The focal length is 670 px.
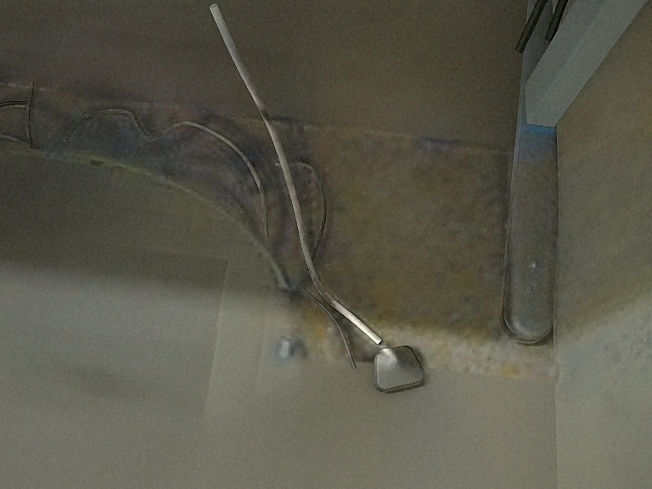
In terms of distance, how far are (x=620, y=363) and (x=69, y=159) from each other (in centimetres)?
81.6

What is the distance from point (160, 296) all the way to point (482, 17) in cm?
75.6

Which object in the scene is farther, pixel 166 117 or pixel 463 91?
pixel 463 91

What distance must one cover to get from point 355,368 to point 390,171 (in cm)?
32.4

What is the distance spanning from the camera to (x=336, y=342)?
37.26 inches

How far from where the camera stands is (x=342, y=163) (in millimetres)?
1063

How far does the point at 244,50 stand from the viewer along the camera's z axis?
3.713 ft

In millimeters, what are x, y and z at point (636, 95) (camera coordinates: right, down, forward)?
(388, -186, 840)

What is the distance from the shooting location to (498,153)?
1.099m

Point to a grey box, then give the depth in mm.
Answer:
(399,372), 912 mm

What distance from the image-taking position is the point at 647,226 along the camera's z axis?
769 mm

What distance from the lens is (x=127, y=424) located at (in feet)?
2.872

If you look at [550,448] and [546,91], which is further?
[546,91]

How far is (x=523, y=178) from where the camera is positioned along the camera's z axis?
3.422 feet

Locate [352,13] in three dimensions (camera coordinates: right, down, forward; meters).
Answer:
(0.047, -0.409, 1.187)

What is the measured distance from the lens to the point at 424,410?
0.920 m

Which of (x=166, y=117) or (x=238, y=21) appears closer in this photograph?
(x=166, y=117)

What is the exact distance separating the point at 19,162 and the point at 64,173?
2.74 inches
